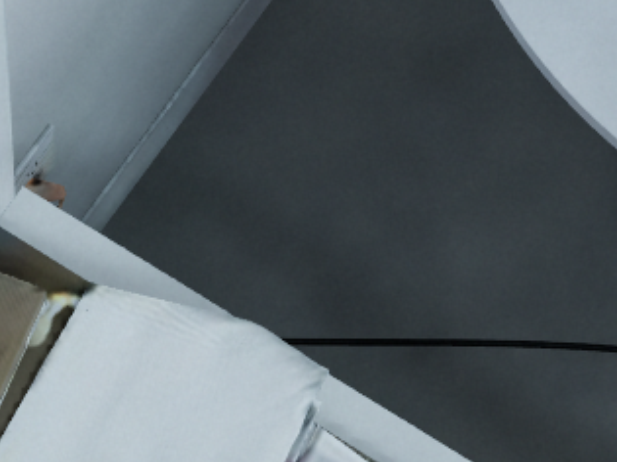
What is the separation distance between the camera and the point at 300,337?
17.723ft

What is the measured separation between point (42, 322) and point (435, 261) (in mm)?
952

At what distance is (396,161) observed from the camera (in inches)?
214.56

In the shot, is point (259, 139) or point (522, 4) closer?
point (522, 4)

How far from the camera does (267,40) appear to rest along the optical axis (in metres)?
5.48

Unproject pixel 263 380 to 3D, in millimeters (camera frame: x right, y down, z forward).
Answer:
(-35, 117, 4508)

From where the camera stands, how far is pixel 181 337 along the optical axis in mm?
4518

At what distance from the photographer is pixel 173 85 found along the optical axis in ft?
17.50

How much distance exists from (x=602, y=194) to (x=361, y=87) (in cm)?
25.0

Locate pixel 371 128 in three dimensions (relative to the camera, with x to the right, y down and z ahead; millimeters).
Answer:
(59, -97, 5458)

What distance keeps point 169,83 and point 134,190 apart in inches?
6.49

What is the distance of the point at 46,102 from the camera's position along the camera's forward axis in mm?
4869

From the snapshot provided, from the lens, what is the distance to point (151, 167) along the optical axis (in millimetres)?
5444

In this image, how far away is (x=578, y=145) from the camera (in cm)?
545.7

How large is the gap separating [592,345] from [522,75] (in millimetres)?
274
